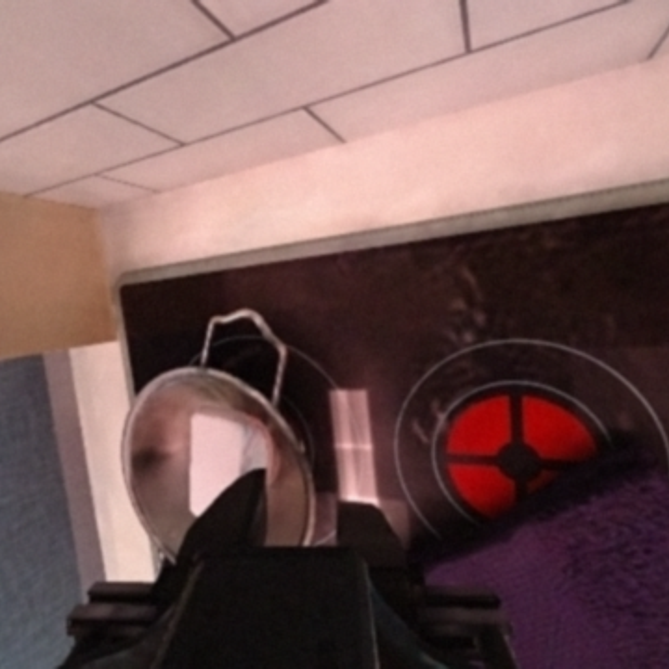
Could you say whether the spot at (47, 197) or the spot at (407, 287) is closer to the end effector tips? Reply in plain English.
For the spot at (47, 197) versus the spot at (407, 287), the item nearer the tool tip is the spot at (407, 287).
